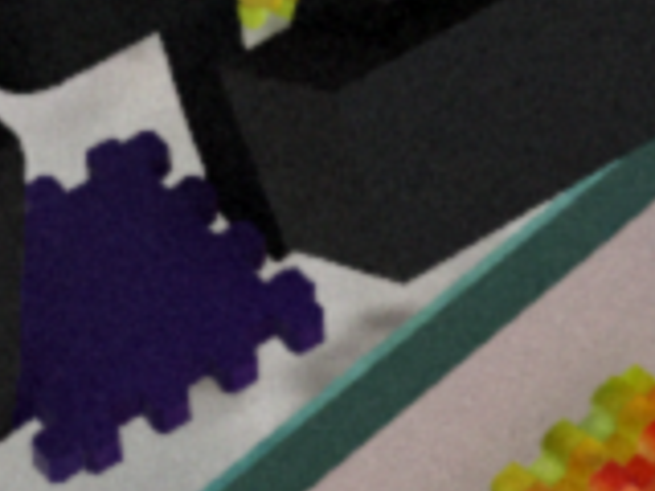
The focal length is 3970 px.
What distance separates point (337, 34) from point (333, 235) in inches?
0.82

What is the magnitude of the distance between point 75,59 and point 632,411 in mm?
185

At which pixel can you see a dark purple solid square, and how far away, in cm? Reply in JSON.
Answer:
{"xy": [165, 313], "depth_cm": 53.7}

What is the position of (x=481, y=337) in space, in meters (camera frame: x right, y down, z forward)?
(0.023, 0.014, 0.596)

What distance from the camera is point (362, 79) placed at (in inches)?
15.68

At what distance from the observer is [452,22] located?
15.90 inches

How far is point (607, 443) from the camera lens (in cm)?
62.7

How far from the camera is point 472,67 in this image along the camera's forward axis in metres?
0.41

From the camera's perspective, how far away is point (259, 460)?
22.17 inches

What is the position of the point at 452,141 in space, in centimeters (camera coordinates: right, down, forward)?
(1.3, -1.1, 40.5)

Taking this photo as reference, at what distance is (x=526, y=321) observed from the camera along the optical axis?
0.60 meters

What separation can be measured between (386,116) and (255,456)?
6.65 inches

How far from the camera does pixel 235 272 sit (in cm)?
54.1

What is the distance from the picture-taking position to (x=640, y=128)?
417mm
